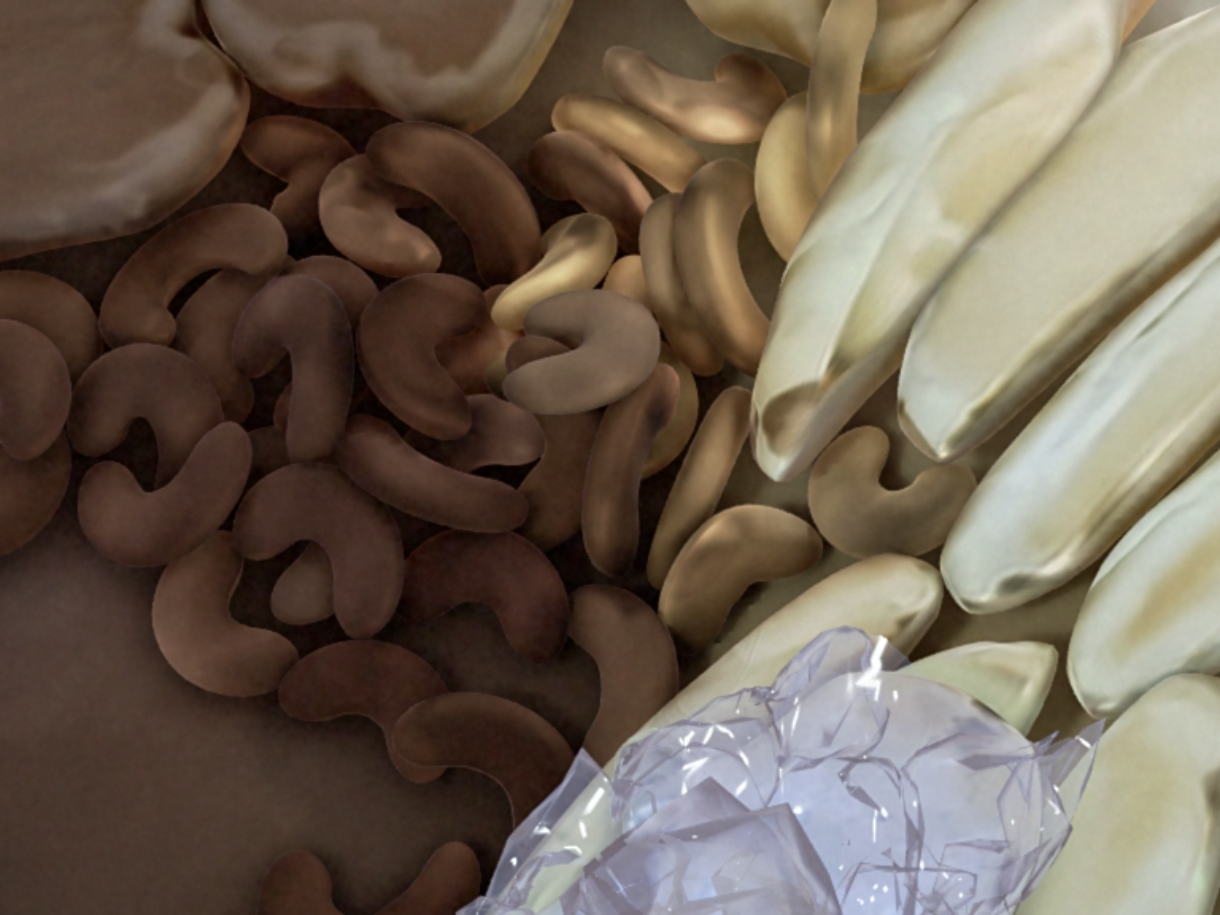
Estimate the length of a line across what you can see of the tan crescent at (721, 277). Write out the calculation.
Physical size ≈ 9.6 cm
Edge pixels: (709, 162), (731, 363)
Apparent size = √((731 - 709)² + (363 - 162)²) = 202 px
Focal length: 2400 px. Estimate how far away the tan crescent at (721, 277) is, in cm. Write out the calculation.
Distance from the camera = focal length · physical size / apparent size = 2400 · 9.6 / 202 = 114.1 cm
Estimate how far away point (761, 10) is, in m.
1.12
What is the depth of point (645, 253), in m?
1.07
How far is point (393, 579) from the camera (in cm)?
102.0
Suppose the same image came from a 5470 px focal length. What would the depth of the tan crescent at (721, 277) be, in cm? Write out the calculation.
Distance from the camera = focal length · physical size / apparent size = 5470 · 9.6 / 202 = 260.0 cm
